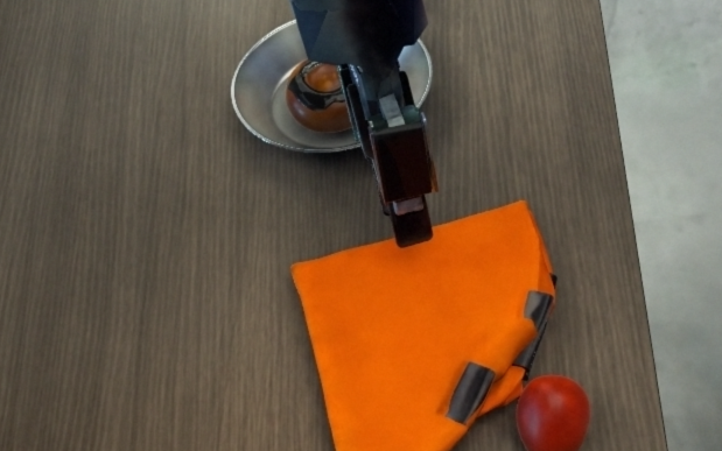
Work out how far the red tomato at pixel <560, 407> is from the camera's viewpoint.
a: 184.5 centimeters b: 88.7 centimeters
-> b
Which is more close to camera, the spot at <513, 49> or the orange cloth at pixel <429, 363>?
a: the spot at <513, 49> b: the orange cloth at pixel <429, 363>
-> b
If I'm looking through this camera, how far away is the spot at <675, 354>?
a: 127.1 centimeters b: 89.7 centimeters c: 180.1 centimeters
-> c
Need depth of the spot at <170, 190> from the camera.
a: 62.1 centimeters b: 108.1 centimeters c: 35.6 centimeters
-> b
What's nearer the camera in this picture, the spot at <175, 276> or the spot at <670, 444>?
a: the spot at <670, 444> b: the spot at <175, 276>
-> b
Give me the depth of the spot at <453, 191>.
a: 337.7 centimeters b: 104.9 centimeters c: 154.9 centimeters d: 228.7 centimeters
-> b
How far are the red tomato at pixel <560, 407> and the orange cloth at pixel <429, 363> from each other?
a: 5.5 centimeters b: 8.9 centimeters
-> b
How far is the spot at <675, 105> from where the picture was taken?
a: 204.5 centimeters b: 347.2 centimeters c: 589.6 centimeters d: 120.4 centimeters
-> a
